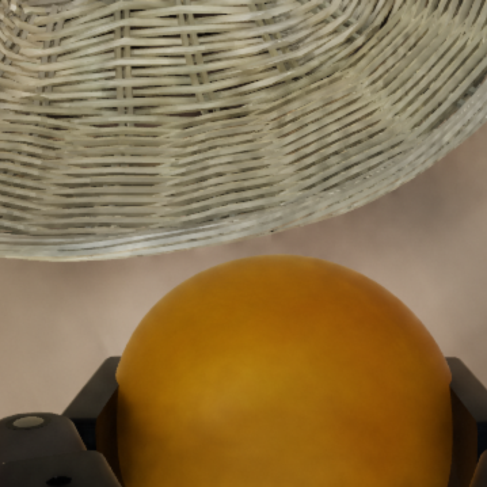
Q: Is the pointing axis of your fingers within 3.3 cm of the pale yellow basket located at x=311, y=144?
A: no
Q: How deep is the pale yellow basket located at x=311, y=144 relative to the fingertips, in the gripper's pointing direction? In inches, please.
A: 3.4 in in the pointing direction.
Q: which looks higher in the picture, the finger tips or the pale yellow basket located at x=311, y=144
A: In the picture, the pale yellow basket located at x=311, y=144 appears higher than the finger tips.
